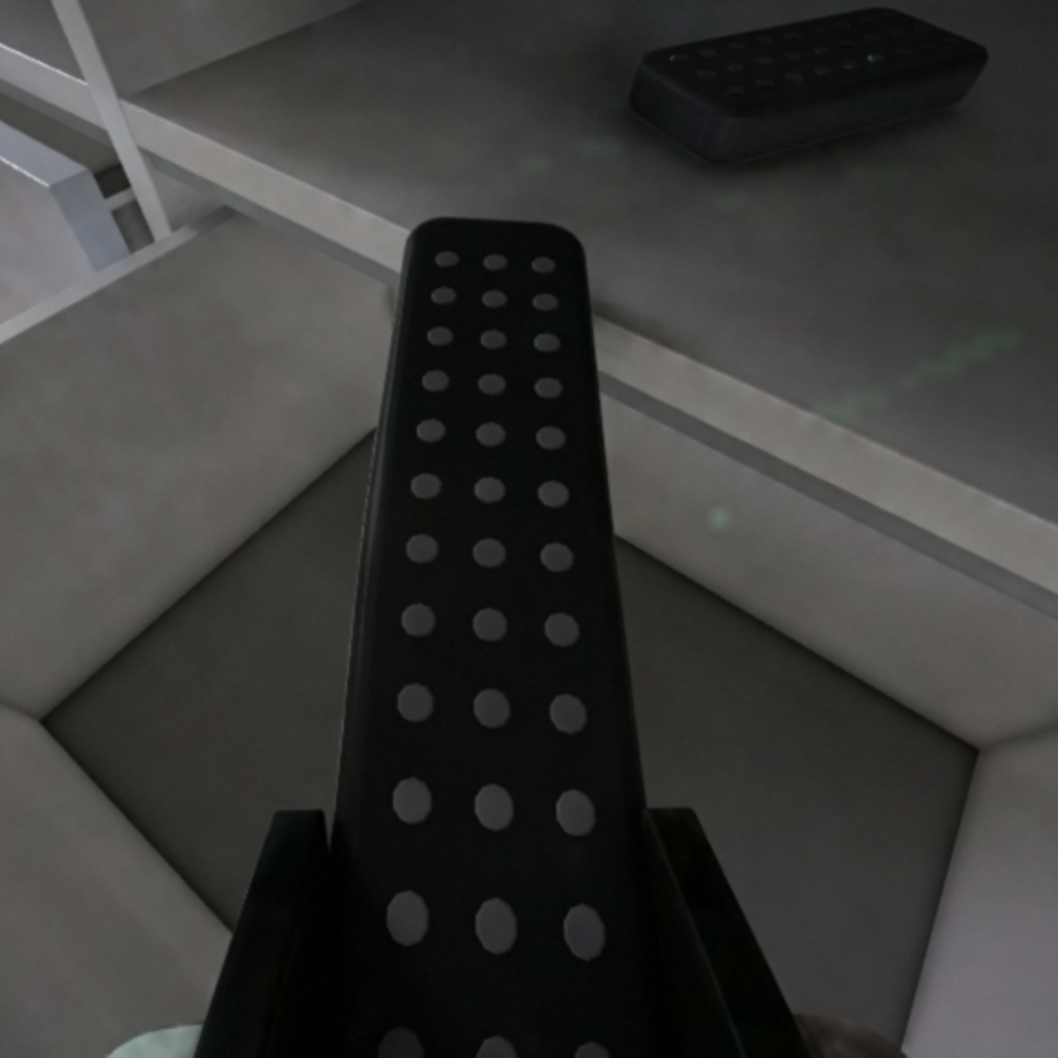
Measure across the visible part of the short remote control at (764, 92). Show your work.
Physical span ~ 14.2 cm
Endpoints: (638, 117), (986, 50)
Apparent span = sqrt((986 - 638)**2 + (117 - 50)**2) = 354 px
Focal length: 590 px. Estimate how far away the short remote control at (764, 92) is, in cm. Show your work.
Depth = focal length * physical span / apparent span = 590 * 14.2 / 354 = 23.7 cm
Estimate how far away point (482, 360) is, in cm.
13.5
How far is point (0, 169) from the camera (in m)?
0.279
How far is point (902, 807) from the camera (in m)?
0.342
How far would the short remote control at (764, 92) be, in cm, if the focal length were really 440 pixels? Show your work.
Depth = focal length * physical span / apparent span = 440 * 14.2 / 354 = 17.6 cm
